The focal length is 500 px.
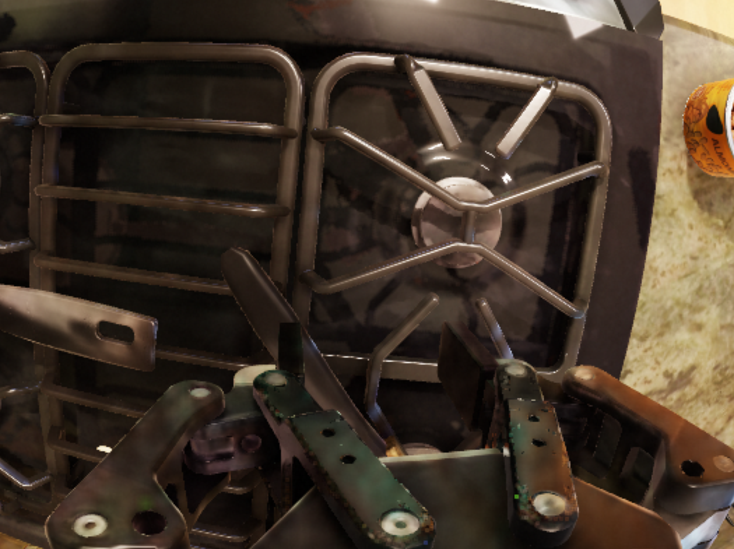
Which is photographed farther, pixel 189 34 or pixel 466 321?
pixel 466 321

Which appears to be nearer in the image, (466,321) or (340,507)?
(340,507)

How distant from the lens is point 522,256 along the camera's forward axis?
0.404 metres

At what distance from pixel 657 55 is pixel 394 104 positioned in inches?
9.33

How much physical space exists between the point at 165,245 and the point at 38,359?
0.158 metres

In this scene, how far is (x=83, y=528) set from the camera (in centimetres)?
6.4

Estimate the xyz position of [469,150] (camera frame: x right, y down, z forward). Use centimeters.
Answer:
(8.1, -9.7, 38.4)

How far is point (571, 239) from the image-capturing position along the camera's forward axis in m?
0.400

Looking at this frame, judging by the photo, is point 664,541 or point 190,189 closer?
point 664,541

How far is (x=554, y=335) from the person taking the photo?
41.7 cm

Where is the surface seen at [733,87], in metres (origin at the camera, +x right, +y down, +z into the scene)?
(0.296, -0.141, 0.310)

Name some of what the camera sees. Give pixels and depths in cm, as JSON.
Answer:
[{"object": "stove grate", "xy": [411, 69], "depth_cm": 30.5}]

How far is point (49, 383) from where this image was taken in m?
0.354

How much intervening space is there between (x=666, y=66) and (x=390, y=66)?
0.255 m

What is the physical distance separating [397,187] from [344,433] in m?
0.310

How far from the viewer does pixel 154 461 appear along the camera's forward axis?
0.084 metres

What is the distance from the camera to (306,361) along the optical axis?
11.74 inches

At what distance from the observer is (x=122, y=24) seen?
13.35 inches
